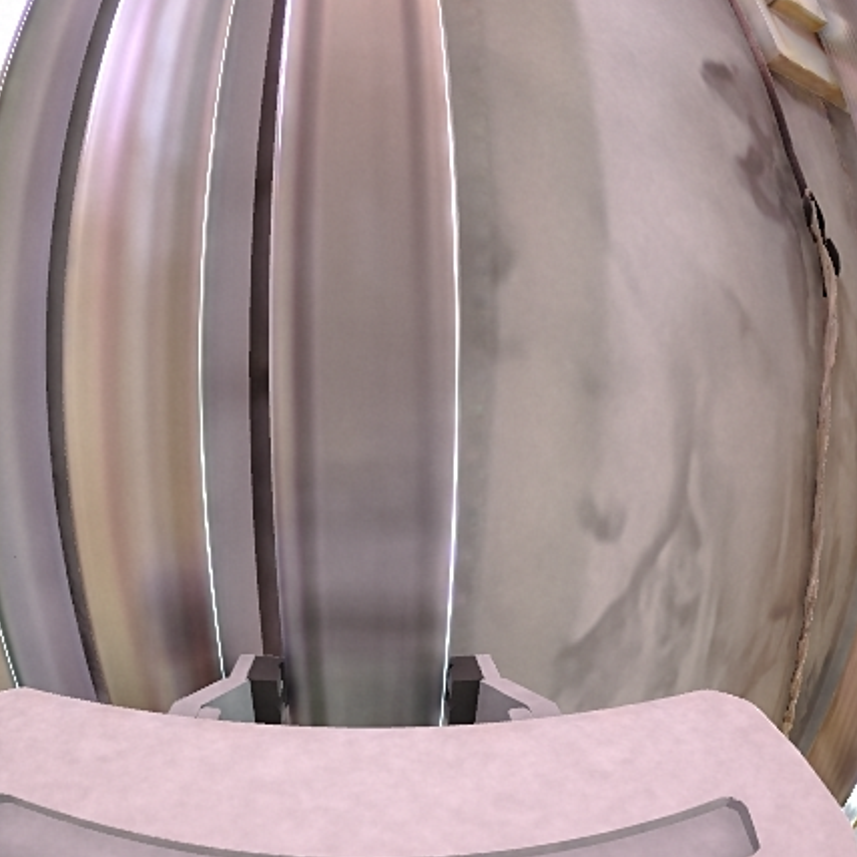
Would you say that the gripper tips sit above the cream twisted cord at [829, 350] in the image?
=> no
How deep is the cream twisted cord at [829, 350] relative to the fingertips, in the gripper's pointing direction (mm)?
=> about 27 mm
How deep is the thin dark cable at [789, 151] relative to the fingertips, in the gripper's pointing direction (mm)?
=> about 32 mm
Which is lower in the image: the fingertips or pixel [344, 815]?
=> pixel [344, 815]
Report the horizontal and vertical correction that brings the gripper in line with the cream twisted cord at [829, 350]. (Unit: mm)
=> 226 mm right, 124 mm up
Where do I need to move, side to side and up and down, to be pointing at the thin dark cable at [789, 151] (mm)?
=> 220 mm right, 232 mm up
